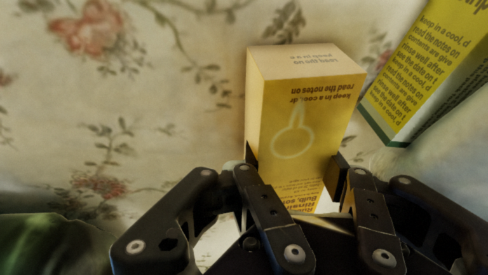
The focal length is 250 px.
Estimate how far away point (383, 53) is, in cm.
14.6
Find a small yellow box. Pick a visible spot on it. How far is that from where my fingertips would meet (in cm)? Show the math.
Where the fingertips would meet: at (287, 153), depth ~ 17.2 cm
Small yellow box: at (284, 82), depth ~ 10.7 cm
Ahead = object depth - fingertip depth = 10.7 - 17.2 = -6.5 cm
Right of the fingertips ~ -1.2 cm
Down from the fingertips ~ -3.4 cm
Total distance = sqrt(ahead**2 + right**2 + down**2) = sqrt((-6.5)**2 + (-1.2)**2 + (-3.4)**2) = 7.4 cm
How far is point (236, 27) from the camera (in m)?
0.124
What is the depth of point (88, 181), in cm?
17.7
